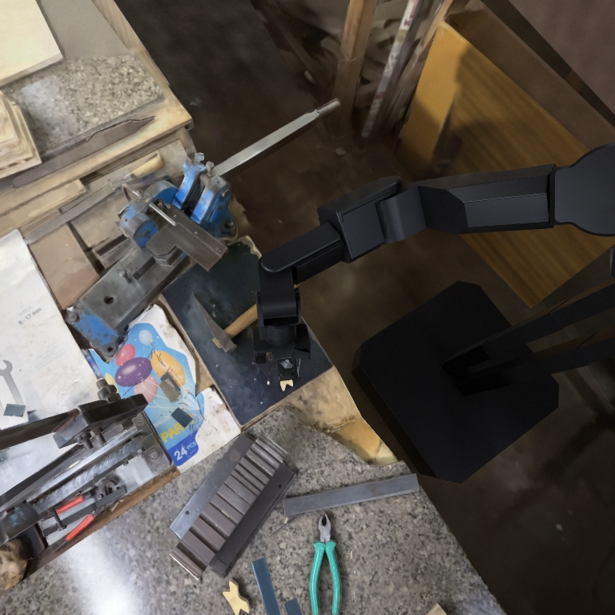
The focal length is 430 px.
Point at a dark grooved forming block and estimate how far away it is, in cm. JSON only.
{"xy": [233, 488], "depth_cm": 73.7}
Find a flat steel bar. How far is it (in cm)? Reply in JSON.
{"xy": [353, 491], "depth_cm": 80.5}
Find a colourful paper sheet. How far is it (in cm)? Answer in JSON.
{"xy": [129, 368], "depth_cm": 88.7}
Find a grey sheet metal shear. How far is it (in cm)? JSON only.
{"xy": [31, 500], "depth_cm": 72.3}
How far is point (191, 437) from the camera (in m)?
0.85
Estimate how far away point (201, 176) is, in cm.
86.9
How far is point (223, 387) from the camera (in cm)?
85.3
